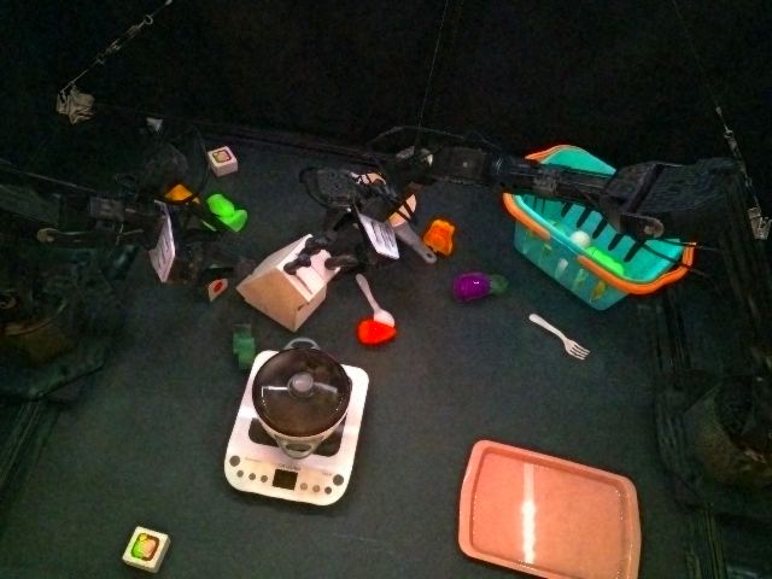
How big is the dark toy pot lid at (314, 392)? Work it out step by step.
True size ~ 11.6 cm
Opposite edges: (252, 392), (351, 392)
Size in pixels = 351 - 252 = 99 px
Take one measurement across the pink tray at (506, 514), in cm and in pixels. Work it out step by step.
True size ~ 22.9 cm
Opposite edges: (460, 494), (640, 541)
Size in pixels = sqrt((640 - 460)**2 + (541 - 494)**2) = 186 px
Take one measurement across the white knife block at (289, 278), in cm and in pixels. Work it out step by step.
True size ~ 10.3 cm
Opposite edges: (267, 257), (317, 306)
Size in pixels = sqrt((317 - 267)**2 + (306 - 257)**2) = 70 px
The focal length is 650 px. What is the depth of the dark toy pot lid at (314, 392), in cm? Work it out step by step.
Depth = focal length * true size / size in pixels = 650 * 11.6 / 99 = 76.2 cm
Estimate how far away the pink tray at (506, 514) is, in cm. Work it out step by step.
Depth = focal length * true size / size in pixels = 650 * 22.9 / 186 = 80.0 cm
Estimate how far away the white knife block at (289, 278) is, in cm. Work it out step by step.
Depth = focal length * true size / size in pixels = 650 * 10.3 / 70 = 95.6 cm
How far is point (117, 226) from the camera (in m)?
0.73
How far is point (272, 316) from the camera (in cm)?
92.0
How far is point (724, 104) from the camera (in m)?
0.96
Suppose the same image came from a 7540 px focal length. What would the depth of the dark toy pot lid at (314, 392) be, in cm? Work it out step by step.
Depth = focal length * true size / size in pixels = 7540 * 11.6 / 99 = 883.5 cm
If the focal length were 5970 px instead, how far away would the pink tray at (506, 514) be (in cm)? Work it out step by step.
Depth = focal length * true size / size in pixels = 5970 * 22.9 / 186 = 735.0 cm
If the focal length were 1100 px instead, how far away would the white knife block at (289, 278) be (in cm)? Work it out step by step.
Depth = focal length * true size / size in pixels = 1100 * 10.3 / 70 = 161.9 cm
